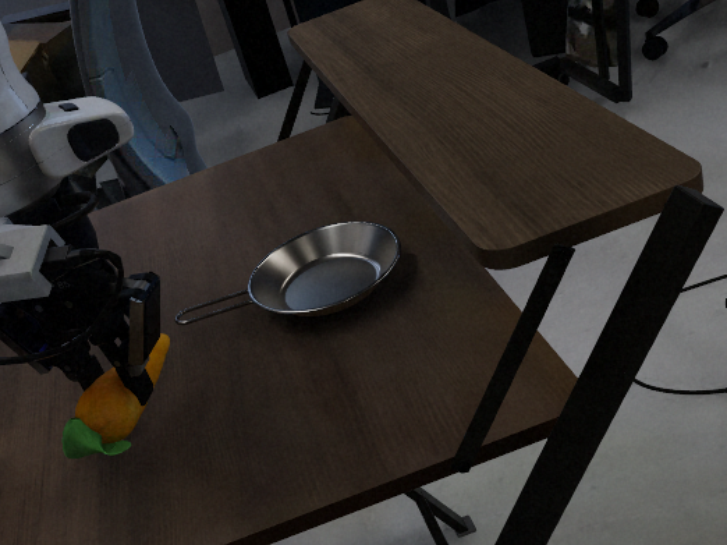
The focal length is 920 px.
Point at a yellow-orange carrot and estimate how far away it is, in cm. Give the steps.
Pixel: (113, 418)
Endpoints: (76, 404), (130, 433)
Apparent size = √((130 − 76)² + (433 − 404)²) = 61 px
Real size ≈ 4.3 cm
Depth = focal length × real size ÷ apparent size = 920 × 4.3 ÷ 61 = 64.9 cm
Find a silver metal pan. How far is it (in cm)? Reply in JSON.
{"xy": [322, 257], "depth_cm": 84.7}
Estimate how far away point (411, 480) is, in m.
0.588
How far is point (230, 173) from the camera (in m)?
1.098
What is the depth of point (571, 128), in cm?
62.6
